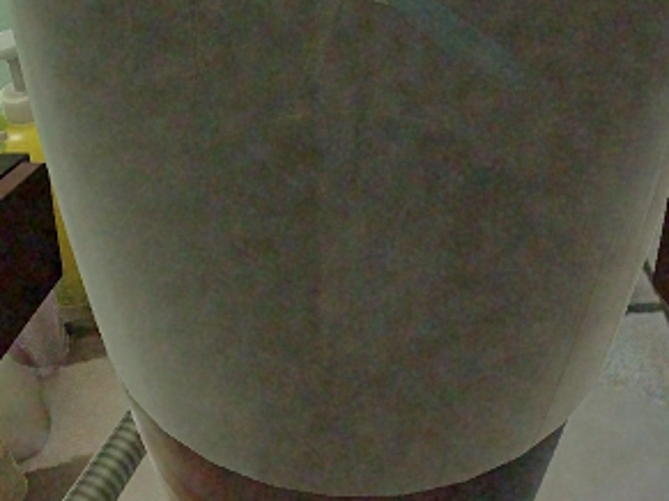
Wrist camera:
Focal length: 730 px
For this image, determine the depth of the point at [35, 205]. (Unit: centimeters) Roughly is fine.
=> Depth: 8 centimeters.
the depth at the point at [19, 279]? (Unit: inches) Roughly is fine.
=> Maybe 3 inches.
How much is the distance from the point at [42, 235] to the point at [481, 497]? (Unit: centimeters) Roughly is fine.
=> The distance is about 6 centimeters.
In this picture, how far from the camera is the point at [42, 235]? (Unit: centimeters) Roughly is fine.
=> I'd estimate 8 centimeters.
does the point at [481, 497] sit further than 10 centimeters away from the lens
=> No.
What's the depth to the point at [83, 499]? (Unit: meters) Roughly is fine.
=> Estimated at 0.18 meters.
